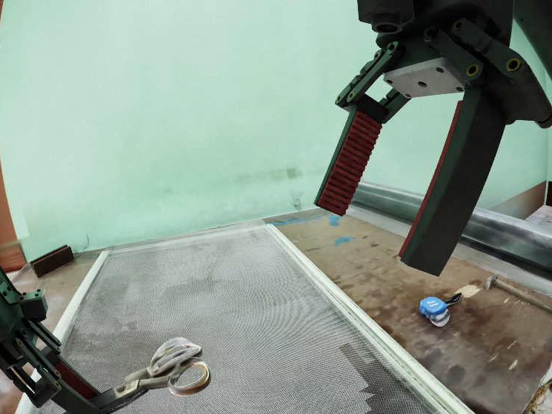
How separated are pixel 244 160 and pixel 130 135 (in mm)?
516

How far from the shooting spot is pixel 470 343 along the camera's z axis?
399 mm

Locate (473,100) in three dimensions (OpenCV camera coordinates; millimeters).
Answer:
(75, -41, 81)

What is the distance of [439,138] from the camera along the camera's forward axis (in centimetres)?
168.2

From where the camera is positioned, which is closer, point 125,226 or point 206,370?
point 206,370

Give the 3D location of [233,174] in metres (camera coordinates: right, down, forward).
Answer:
(-0.191, -0.145, 1.213)

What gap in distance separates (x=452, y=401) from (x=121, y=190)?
4.084ft

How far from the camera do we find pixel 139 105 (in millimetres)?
1000

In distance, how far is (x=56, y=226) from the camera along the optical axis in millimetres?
951

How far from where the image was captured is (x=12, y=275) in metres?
0.879

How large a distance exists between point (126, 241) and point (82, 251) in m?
0.225

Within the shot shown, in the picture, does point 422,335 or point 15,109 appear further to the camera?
point 15,109

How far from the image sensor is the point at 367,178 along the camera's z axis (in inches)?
58.86

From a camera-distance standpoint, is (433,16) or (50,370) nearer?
(433,16)

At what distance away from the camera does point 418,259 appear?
0.304 ft

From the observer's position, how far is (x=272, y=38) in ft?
3.723

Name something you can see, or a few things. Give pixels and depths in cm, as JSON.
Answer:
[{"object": "wooden handled hammer", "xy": [532, 300], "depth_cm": 43.1}, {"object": "scissors", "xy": [141, 381], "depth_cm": 23.0}, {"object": "blue tape measure", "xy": [426, 307], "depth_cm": 50.3}, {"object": "dark brown block", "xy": [46, 267], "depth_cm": 80.7}]

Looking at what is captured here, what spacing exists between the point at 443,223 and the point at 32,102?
1.394m
